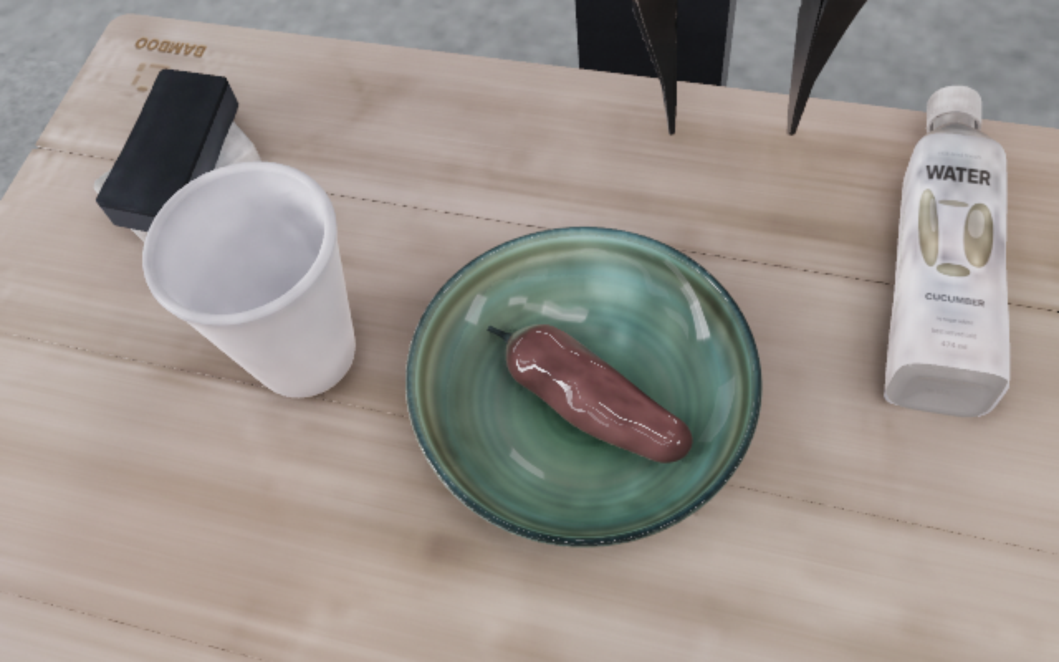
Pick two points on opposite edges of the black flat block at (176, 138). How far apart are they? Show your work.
True span ≈ 12.4 cm
Opposite edges: (132, 229), (209, 74)
Span in pixels = √((209 - 132)² + (229 - 74)²) = 173 px
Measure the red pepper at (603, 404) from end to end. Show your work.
True span ≈ 12.3 cm
Opposite edges: (510, 332), (677, 461)
Span in pixels = √((677 - 510)² + (461 - 332)²) = 211 px
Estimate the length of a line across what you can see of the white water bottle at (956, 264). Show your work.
True span ≈ 6.1 cm
Opposite edges: (896, 260), (1005, 268)
Span in pixels = √((1005 - 896)² + (268 - 260)²) = 109 px
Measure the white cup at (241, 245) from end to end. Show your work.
True span ≈ 13.0 cm
Opposite edges: (174, 193), (353, 332)
Span in pixels = √((353 - 174)² + (332 - 193)²) = 227 px
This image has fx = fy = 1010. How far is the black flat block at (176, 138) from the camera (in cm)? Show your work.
Distance from the camera = focal length · true span / span in pixels = 1010 · 12.4 / 173 = 72.4 cm
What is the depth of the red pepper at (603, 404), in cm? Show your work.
Distance from the camera = focal length · true span / span in pixels = 1010 · 12.3 / 211 = 58.9 cm
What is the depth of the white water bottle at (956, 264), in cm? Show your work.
Distance from the camera = focal length · true span / span in pixels = 1010 · 6.1 / 109 = 56.5 cm
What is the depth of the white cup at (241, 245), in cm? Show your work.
Distance from the camera = focal length · true span / span in pixels = 1010 · 13.0 / 227 = 57.8 cm
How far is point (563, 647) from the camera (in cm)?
54.9
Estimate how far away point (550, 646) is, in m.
0.550
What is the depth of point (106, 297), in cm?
68.8
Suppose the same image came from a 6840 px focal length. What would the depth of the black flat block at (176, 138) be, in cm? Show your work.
Distance from the camera = focal length · true span / span in pixels = 6840 · 12.4 / 173 = 490.3 cm
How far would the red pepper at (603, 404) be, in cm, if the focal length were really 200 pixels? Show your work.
Distance from the camera = focal length · true span / span in pixels = 200 · 12.3 / 211 = 11.7 cm
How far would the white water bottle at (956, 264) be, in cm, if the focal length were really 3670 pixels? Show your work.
Distance from the camera = focal length · true span / span in pixels = 3670 · 6.1 / 109 = 205.4 cm
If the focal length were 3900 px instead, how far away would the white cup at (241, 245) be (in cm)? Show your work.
Distance from the camera = focal length · true span / span in pixels = 3900 · 13.0 / 227 = 223.3 cm
